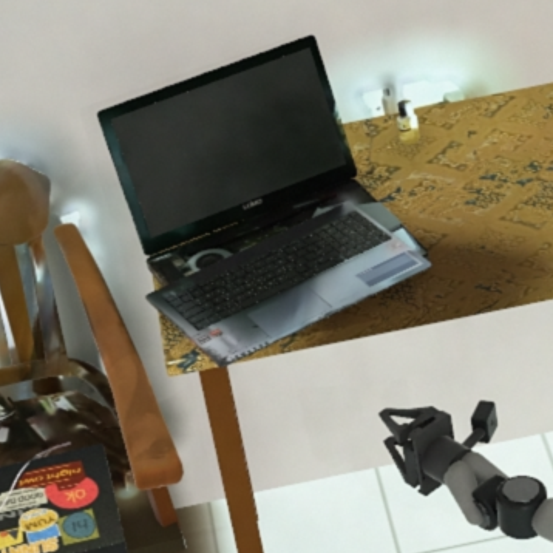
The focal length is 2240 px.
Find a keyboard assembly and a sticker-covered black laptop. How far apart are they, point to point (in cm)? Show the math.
Keyboard assembly: pixel (308, 281), depth ≈ 331.3 cm
Sticker-covered black laptop: pixel (48, 535), depth ≈ 348.1 cm
Gap across the image ≈ 56.1 cm
Depth gap = 348.1 - 331.3 = 16.8 cm
Straight-line distance = sqrt(gap across the image^2 + depth gap^2) = sqrt(56.1^2 + 16.8^2) = 58.6 cm
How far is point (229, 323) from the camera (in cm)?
325.5
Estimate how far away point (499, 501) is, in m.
2.808
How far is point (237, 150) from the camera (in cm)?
345.6
